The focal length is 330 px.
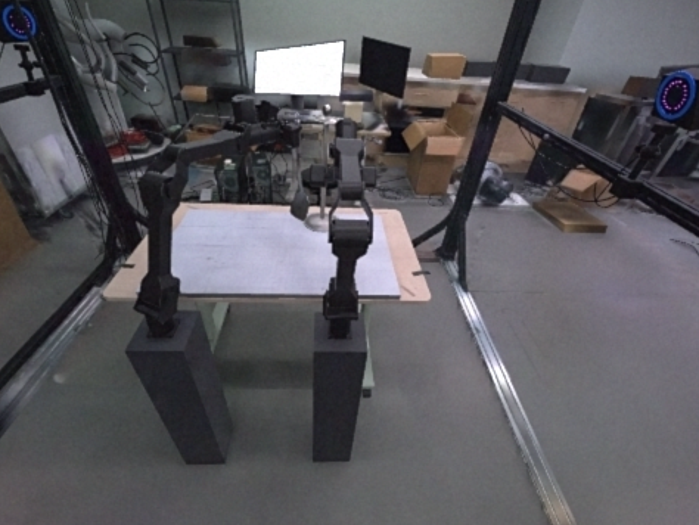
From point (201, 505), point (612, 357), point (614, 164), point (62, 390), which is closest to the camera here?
point (614, 164)

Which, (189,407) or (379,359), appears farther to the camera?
(379,359)

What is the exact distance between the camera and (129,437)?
1257 mm

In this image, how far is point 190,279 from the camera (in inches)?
40.26

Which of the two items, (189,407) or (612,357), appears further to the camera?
(612,357)

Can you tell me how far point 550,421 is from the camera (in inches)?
56.82

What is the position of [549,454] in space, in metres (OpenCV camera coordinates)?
(0.792, 0.766, 1.329)

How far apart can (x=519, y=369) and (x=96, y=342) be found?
2061mm

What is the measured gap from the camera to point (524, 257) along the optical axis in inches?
95.45

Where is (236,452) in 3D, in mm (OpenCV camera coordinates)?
(-429, 719, 1246)

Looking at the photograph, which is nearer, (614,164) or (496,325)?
(614,164)

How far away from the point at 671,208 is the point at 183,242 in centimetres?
142.3

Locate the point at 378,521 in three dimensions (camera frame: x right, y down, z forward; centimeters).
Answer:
(9.6, 87.1, 111.0)

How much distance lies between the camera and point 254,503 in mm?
1121

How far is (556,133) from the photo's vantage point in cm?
127.9

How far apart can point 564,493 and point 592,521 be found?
0.100m

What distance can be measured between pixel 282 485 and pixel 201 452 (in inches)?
12.18

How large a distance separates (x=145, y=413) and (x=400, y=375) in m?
1.098

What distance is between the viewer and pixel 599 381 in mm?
1626

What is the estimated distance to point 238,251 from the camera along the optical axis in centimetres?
115.5

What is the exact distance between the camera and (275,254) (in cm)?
115.7

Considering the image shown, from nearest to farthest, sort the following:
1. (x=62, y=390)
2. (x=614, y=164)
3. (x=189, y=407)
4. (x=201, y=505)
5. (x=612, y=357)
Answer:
(x=189, y=407) < (x=614, y=164) < (x=201, y=505) < (x=62, y=390) < (x=612, y=357)

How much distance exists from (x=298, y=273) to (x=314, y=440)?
0.576 m
